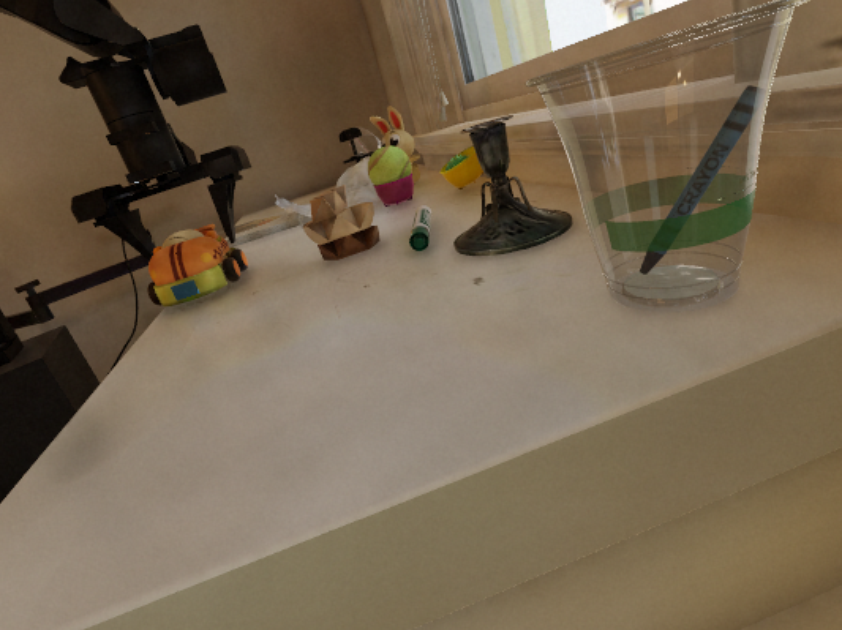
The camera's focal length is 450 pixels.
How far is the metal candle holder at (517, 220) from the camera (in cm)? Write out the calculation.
Actual size ~ 9.5 cm
Edge pixels: (477, 125), (519, 250)
Size in the image = sqrt((519 - 477)**2 + (250 - 125)**2) = 132 px
Depth = focal length * actual size / size in the image = 450 * 9.5 / 132 = 32.4 cm
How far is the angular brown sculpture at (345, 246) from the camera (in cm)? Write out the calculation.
Actual size ~ 6.1 cm
Edge pixels: (322, 255), (378, 234)
Size in the image = sqrt((378 - 322)**2 + (255 - 234)**2) = 60 px
Depth = focal length * actual size / size in the image = 450 * 6.1 / 60 = 45.8 cm
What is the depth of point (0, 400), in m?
0.458
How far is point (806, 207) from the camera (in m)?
0.238
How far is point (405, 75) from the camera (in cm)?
85.4
